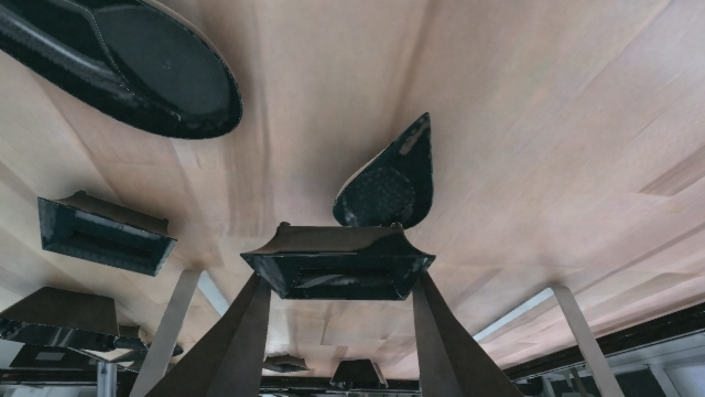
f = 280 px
Ranking the black drop-shaped mini plate located at [392, 194] and the black square mini plate located at [321, 253] by distance from the camera, which comes out farther? black drop-shaped mini plate
Give me the range from the camera to the black wavy square bowl located at [95, 318]. Answer in centimeters. Digits only. 24.8
Find the depth of the spot at [375, 200]. Answer in centimeters. Digits only. 15.7
Estimate the real-world distance between the black wavy square bowl located at [95, 318] and the black square mini plate located at [321, 253]. Answer in centimeters. Digits only. 28.2
Quick sanity check: the spot at [528, 39] more than 20 cm out from the camera? no
Guess how far the spot at [22, 199] is from the lens. Answer in centimeters. Digits only. 16.0
